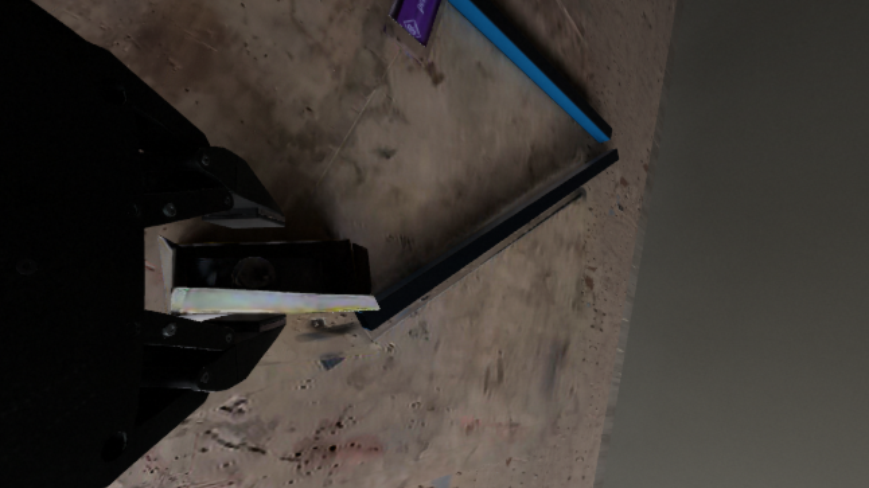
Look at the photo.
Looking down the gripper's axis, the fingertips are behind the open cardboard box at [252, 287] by 0.11 m.
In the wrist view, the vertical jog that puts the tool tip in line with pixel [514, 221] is 0.08 m up.
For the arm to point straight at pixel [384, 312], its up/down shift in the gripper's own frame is 0.05 m down.
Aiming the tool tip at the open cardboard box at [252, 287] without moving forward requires 0.07 m left and 0.01 m down.
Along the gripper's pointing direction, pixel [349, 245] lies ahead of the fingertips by 0.16 m.
